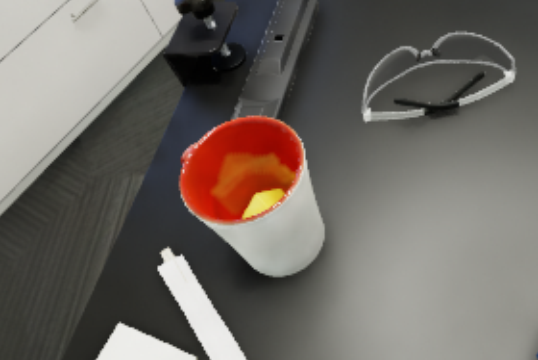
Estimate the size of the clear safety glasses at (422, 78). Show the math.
Real size ≈ 13.8 cm
Edges: (363, 95), (511, 54)
Size in pixels = √((511 − 363)² + (95 − 54)²) = 154 px
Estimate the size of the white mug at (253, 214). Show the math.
Real size ≈ 12.6 cm
Edges: (229, 121), (269, 275)
Size in pixels = √((269 − 229)² + (275 − 121)²) = 159 px
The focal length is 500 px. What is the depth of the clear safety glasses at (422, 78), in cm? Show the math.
Distance from the camera = focal length × real size / size in pixels = 500 × 13.8 / 154 = 44.8 cm
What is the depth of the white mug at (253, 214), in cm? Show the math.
Distance from the camera = focal length × real size / size in pixels = 500 × 12.6 / 159 = 39.6 cm
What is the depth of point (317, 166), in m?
0.464
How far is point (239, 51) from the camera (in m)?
0.553
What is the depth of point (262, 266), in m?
0.398
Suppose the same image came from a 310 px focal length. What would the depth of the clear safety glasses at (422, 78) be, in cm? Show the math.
Distance from the camera = focal length × real size / size in pixels = 310 × 13.8 / 154 = 27.8 cm
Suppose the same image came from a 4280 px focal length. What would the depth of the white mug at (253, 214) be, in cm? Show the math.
Distance from the camera = focal length × real size / size in pixels = 4280 × 12.6 / 159 = 339.2 cm
